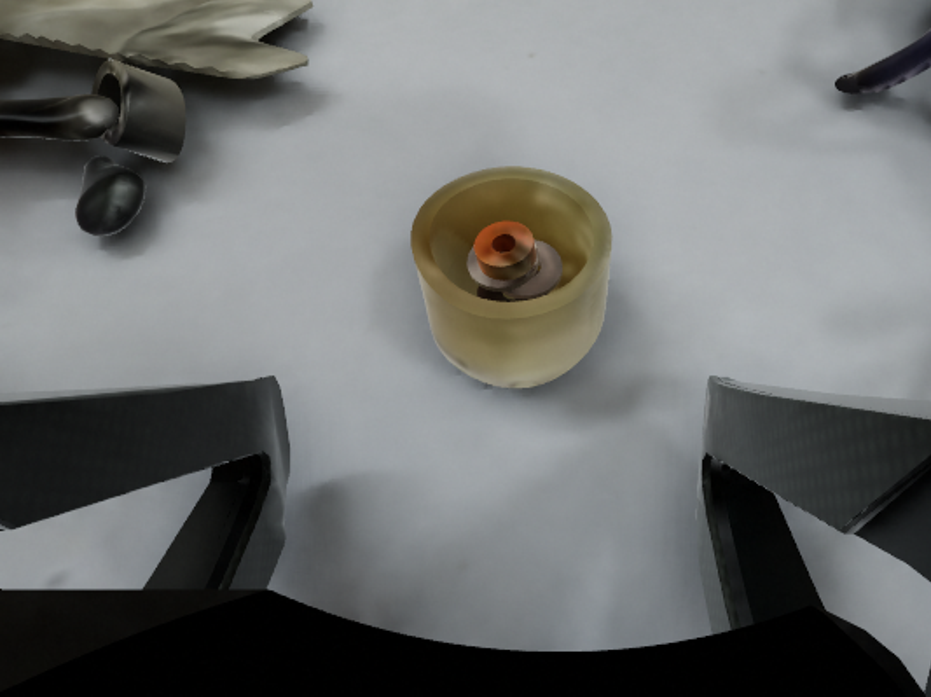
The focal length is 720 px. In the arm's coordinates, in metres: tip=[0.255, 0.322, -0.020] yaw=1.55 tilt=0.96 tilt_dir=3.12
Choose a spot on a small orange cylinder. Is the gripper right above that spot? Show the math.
Small orange cylinder: pixel (514, 269)
Where the gripper would land: (495, 462)
Offset right in the picture ≈ 0.004 m
Offset up in the picture ≈ 0.024 m
Picture right, in the arm's axes = (cos(yaw), sin(yaw)) = (cos(1.55), sin(1.55)) = (0.021, 1.000)
Picture up, in the arm's axes = (-sin(yaw), cos(yaw)) = (-1.000, 0.021)
Move = offset right × picture right + offset up × picture up = 0.004 × (0.021, 1.000) + 0.024 × (-1.000, 0.021) = (-0.024, 0.005) m
Target = tip + move = (0.255, 0.322) + (-0.024, 0.005) = (0.231, 0.327) m
Distance to move = √((-0.024)² + 0.005²) = 0.025 m
Lined up (within 0.02 m)? 0.025 ≥ 0.02, so no
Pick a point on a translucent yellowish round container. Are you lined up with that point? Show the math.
Translucent yellowish round container: pixel (566, 315)
Where the gripper would land: (495, 462)
Offset right in the picture ≈ 0.011 m
Offset up in the picture ≈ 0.016 m
Picture right, in the arm's axes = (cos(yaw), sin(yaw)) = (cos(1.55), sin(1.55)) = (0.021, 1.000)
Picture up, in the arm's axes = (-sin(yaw), cos(yaw)) = (-1.000, 0.021)
Move = offset right × picture right + offset up × picture up = 0.011 × (0.021, 1.000) + 0.016 × (-1.000, 0.021) = (-0.016, 0.011) m
Target = tip + move = (0.255, 0.322) + (-0.016, 0.011) = (0.239, 0.333) m
Distance to move = √((-0.016)² + 0.011²) = 0.019 m
Lined up (within 0.02 m)? 0.019 < 0.02, so yes
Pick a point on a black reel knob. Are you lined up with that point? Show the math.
Black reel knob: pixel (107, 191)
Where the gripper would land: (495, 462)
Offset right in the picture ≈ -0.071 m
Offset up in the picture ≈ 0.050 m
Picture right, in the arm's axes = (cos(yaw), sin(yaw)) = (cos(1.55), sin(1.55)) = (0.021, 1.000)
Picture up, in the arm's axes = (-sin(yaw), cos(yaw)) = (-1.000, 0.021)
Move = offset right × picture right + offset up × picture up = -0.071 × (0.021, 1.000) + 0.050 × (-1.000, 0.021) = (-0.051, -0.070) m
Target = tip + move = (0.255, 0.322) + (-0.051, -0.070) = (0.204, 0.252) m
Distance to move = √((-0.051)² + (-0.070)²) = 0.087 m
Lined up (within 0.02 m)? 0.087 ≥ 0.02, so no
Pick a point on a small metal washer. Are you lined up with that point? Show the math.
Small metal washer: pixel (477, 280)
Where the gripper would land: (495, 462)
Offset right in the picture ≈ -0.003 m
Offset up in the picture ≈ 0.025 m
Picture right, in the arm's axes = (cos(yaw), sin(yaw)) = (cos(1.55), sin(1.55)) = (0.021, 1.000)
Picture up, in the arm's axes = (-sin(yaw), cos(yaw)) = (-1.000, 0.021)
Move = offset right × picture right + offset up × picture up = -0.003 × (0.021, 1.000) + 0.025 × (-1.000, 0.021) = (-0.025, -0.002) m
Target = tip + move = (0.255, 0.322) + (-0.025, -0.002) = (0.230, 0.320) m
Distance to move = √((-0.025)² + (-0.002)²) = 0.025 m
Lined up (within 0.02 m)? 0.025 ≥ 0.02, so no
